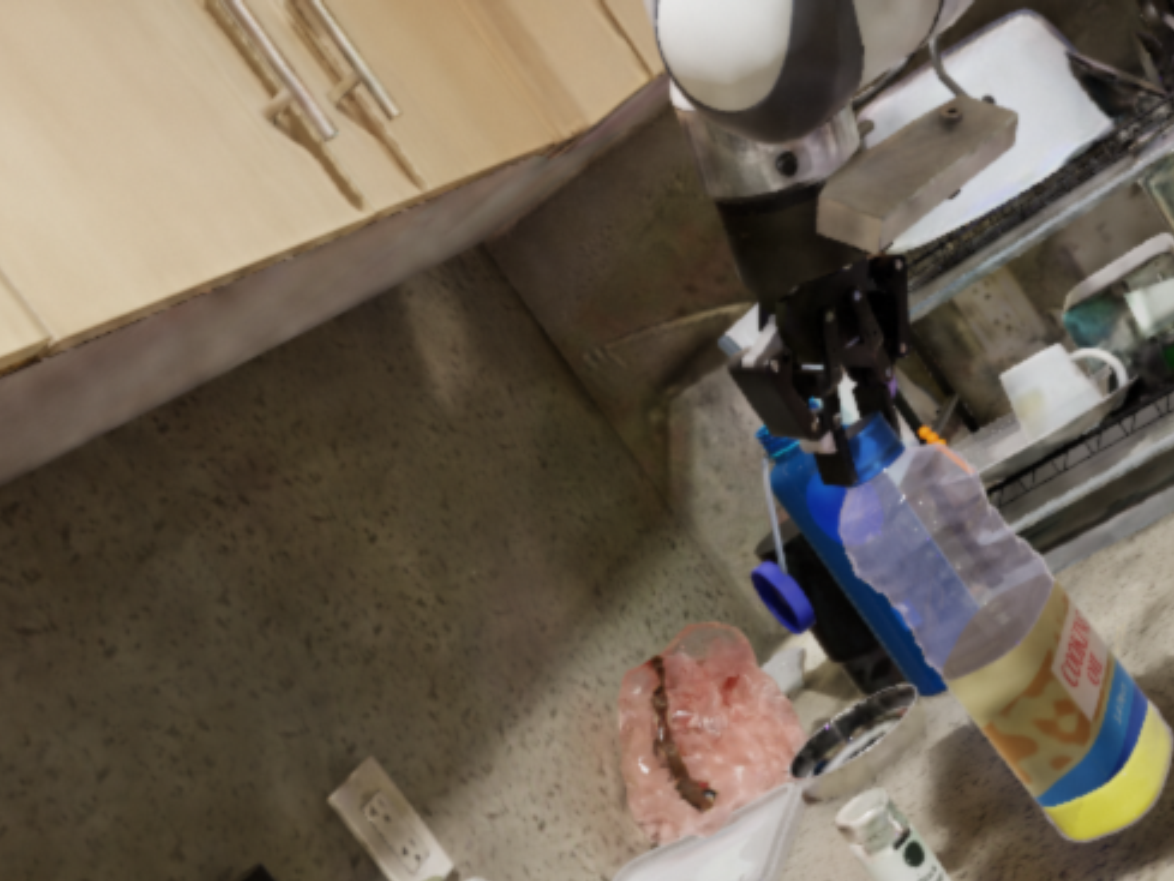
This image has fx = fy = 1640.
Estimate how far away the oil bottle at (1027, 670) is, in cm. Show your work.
True span ≈ 24.9 cm
Edges: (879, 473), (1139, 818)
Apparent span = √((1139 − 879)² + (818 − 473)²) = 432 px
Depth = focal length × true span ÷ apparent span = 1640 × 24.9 ÷ 432 = 94.5 cm
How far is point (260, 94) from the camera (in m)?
1.09
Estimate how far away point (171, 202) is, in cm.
95.4
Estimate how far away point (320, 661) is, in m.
1.33
